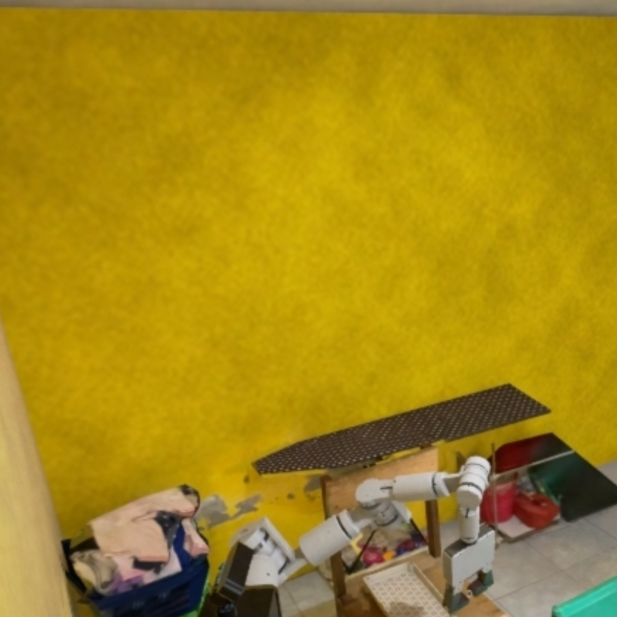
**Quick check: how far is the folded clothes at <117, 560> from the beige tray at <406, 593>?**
1.03m

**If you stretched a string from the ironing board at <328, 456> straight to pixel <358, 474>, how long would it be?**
0.86m

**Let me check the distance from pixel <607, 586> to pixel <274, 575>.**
1.15m

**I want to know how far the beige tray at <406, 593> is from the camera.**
2.06m

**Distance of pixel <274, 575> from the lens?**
1.69m

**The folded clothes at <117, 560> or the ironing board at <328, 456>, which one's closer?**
the folded clothes

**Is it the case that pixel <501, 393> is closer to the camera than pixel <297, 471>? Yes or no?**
no

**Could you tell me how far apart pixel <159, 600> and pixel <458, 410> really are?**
1.67m

